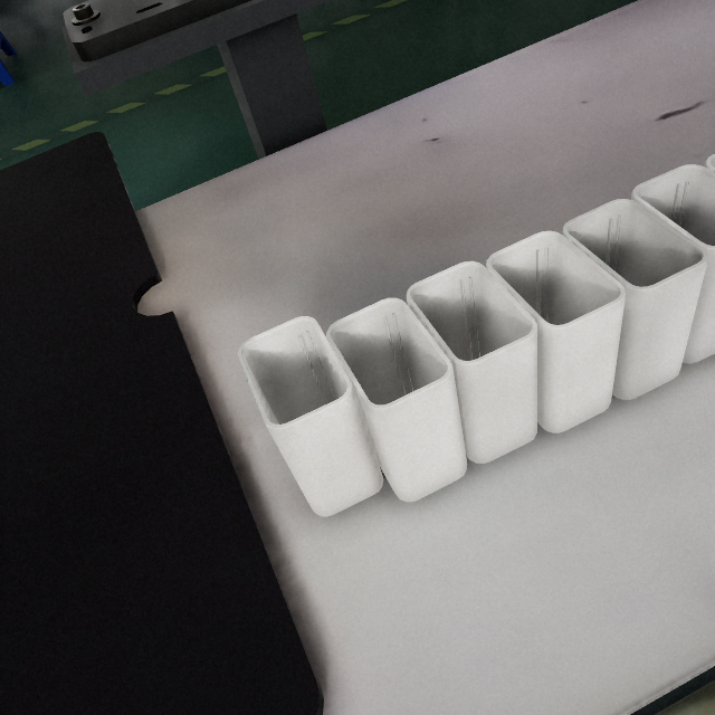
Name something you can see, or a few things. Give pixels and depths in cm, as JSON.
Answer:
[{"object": "white case", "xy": [667, 267], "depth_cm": 18.9}]

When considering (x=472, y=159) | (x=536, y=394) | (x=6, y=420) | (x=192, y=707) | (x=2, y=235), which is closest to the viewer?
(x=192, y=707)

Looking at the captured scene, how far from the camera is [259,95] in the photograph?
1.304ft

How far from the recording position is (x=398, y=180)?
12.23 inches

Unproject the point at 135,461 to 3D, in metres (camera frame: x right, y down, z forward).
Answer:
(-0.076, 0.036, 0.222)

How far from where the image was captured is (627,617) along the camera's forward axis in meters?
0.162

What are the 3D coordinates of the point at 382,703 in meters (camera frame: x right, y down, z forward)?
(0.006, 0.086, 0.160)

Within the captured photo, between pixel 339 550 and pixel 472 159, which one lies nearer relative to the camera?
pixel 339 550

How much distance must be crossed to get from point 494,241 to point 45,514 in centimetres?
19.6

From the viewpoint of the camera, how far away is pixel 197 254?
305mm

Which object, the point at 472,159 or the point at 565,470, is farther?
the point at 472,159

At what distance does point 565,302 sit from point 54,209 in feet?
0.930

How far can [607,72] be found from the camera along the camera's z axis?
13.23 inches

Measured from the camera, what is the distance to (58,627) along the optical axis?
0.614 feet

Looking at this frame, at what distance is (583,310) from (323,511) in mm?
99

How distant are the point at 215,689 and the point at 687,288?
16.3 centimetres

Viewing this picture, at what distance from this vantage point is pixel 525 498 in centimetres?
18.8

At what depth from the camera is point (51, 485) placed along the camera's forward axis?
0.223m
